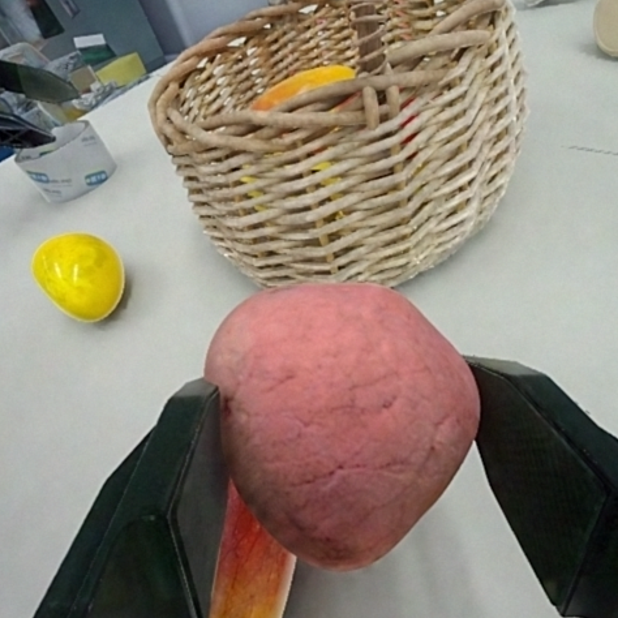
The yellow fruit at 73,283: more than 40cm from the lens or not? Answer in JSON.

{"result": false}

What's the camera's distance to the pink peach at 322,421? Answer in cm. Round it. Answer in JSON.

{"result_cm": 6}

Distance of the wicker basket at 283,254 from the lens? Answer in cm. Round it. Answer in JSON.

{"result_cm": 21}

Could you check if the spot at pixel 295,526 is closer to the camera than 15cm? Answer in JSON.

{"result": true}

